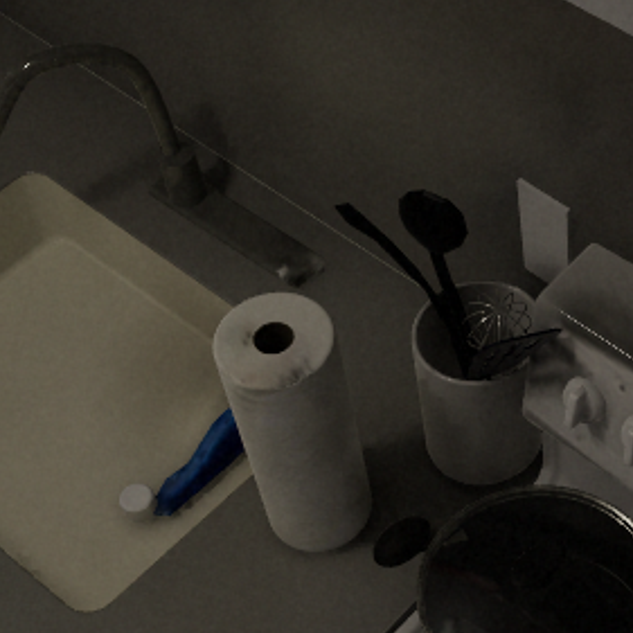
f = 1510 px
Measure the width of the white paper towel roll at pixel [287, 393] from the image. 0.4 ft
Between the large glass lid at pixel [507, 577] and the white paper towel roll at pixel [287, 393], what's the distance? 0.8 ft
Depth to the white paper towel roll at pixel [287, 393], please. 4.4 ft
